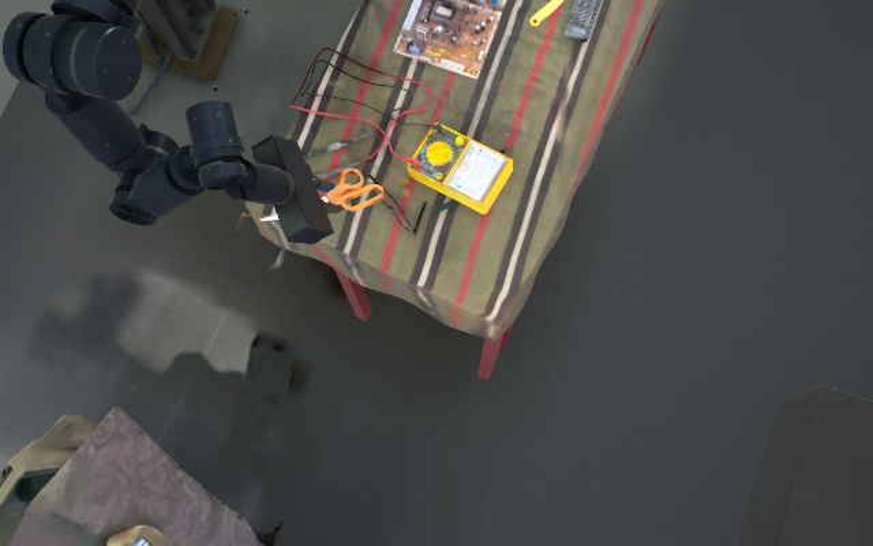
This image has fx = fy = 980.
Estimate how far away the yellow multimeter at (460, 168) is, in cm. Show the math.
Physical size ≈ 16.1 cm
Edges: (418, 146), (501, 189)
Size in pixels = sqrt((501 - 418)^2 + (189 - 146)^2) = 93 px
Depth = focal length * physical size / size in pixels = 980 * 16.1 / 93 = 169.7 cm
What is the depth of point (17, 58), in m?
1.246
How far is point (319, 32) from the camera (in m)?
2.163
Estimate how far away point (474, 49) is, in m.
1.755
